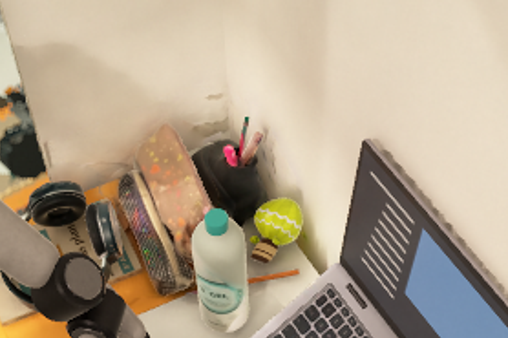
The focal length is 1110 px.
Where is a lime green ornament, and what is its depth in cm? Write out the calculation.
Pixel: (271, 225)
Endpoints: (272, 259), (282, 197)
Span in the image = sqrt((282 - 272)**2 + (259 - 197)**2) = 63 px
Actual span ~ 8.6 cm
Distance = focal length * actual span / span in the image = 1110 * 8.6 / 63 = 151.5 cm
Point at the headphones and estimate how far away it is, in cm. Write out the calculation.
Pixel: (68, 200)
Endpoints: (38, 188), (122, 252)
Span in the image = sqrt((122 - 38)**2 + (252 - 188)**2) = 106 px
Actual span ~ 14.2 cm
Distance = focal length * actual span / span in the image = 1110 * 14.2 / 106 = 148.7 cm
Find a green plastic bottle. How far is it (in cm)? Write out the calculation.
Pixel: (212, 258)
Endpoints: (195, 276), (246, 274)
Span in the image = sqrt((246 - 195)**2 + (276 - 274)**2) = 51 px
Actual span ~ 6.4 cm
Distance = focal length * actual span / span in the image = 1110 * 6.4 / 51 = 139.3 cm
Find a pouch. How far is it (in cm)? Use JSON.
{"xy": [183, 201], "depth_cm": 149.4}
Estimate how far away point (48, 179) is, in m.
1.575
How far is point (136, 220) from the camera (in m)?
1.561
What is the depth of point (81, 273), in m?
1.174
